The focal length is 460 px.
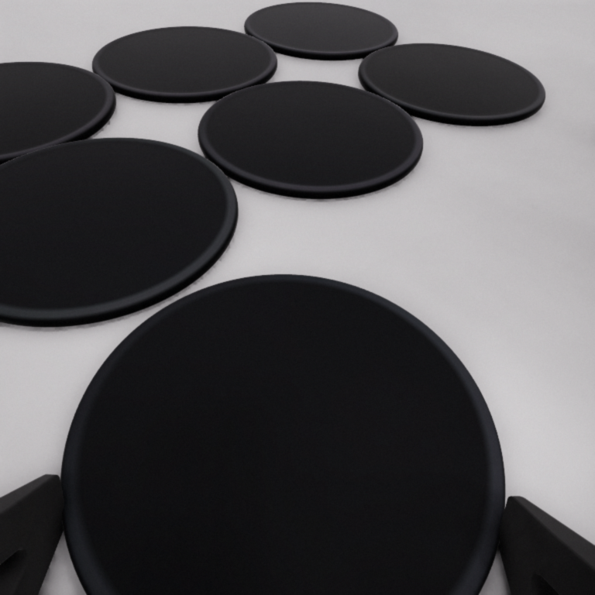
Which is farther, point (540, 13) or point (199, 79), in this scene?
point (540, 13)

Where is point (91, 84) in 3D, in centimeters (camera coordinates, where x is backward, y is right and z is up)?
(-25.2, -11.4, 11.8)

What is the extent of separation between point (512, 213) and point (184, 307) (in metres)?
0.143

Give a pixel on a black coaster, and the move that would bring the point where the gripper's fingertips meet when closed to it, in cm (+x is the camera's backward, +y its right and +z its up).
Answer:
[109,244], offset (-6.1, -6.4, 6.7)

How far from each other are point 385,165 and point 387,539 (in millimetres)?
157

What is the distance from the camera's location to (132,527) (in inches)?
4.01

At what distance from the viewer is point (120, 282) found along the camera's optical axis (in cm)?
15.2

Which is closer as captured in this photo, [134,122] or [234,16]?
[134,122]

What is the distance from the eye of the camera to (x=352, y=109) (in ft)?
0.803

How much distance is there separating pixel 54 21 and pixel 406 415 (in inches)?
14.68

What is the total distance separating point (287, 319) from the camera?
145mm

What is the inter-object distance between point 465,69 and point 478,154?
0.097m

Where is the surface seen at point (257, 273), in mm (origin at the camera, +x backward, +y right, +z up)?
(-165, -14, 9)

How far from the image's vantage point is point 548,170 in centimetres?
22.0

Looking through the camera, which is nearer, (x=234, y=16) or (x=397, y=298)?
(x=397, y=298)

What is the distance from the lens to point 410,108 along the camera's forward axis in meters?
0.250

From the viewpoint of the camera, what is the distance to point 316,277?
0.158m

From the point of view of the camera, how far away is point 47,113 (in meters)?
0.228
